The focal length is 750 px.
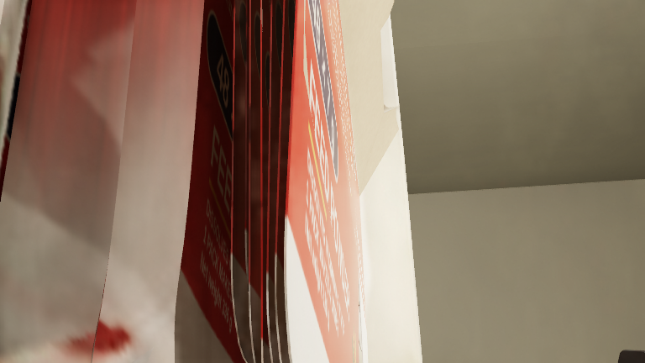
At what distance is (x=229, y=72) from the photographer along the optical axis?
244 millimetres

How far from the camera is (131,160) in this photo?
189mm

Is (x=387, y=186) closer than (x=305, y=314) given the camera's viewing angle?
No

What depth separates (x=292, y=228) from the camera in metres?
0.130

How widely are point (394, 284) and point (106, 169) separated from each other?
0.349m

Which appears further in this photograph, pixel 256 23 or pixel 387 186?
pixel 387 186

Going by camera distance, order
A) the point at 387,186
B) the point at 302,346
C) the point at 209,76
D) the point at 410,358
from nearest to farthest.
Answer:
1. the point at 302,346
2. the point at 209,76
3. the point at 410,358
4. the point at 387,186

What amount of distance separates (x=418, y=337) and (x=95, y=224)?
13.65 inches

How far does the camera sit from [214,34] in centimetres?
22.1

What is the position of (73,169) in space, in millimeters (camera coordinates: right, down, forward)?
(-63, -3, 191)

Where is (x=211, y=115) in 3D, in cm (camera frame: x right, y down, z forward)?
(-3.2, -1.9, 21.4)

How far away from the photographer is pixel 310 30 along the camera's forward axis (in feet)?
0.560

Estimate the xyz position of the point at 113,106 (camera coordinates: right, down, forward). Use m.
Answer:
(-0.055, -0.020, 0.197)

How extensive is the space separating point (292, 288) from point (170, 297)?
5.7 centimetres

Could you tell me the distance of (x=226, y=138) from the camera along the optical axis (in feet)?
0.779

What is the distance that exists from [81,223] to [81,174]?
0.014 m

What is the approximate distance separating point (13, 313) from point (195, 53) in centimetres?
8.0

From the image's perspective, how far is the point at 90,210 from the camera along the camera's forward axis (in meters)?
0.185

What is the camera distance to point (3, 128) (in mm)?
200

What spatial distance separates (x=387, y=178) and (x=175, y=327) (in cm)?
38.9

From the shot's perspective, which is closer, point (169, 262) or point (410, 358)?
point (169, 262)

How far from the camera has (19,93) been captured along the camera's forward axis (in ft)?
0.667

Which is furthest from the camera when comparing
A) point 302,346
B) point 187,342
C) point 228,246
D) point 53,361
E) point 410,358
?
point 410,358
